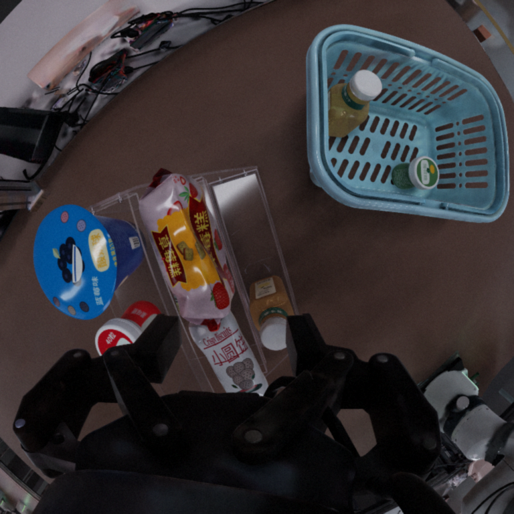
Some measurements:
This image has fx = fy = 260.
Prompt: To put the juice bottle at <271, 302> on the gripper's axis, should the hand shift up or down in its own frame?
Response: down

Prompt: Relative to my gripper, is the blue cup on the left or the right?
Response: left

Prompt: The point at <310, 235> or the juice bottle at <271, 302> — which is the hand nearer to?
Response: the juice bottle at <271, 302>

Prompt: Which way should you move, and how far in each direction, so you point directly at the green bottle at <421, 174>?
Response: right: 279mm / up: 141mm

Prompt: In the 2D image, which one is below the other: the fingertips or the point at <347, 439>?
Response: the point at <347, 439>

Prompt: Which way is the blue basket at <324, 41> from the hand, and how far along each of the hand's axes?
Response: right: 99mm / up: 288mm / forward: 112mm

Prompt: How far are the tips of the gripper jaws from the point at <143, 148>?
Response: roughly 389mm

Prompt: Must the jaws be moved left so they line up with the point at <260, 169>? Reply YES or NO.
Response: NO

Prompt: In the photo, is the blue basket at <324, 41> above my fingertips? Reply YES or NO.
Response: YES

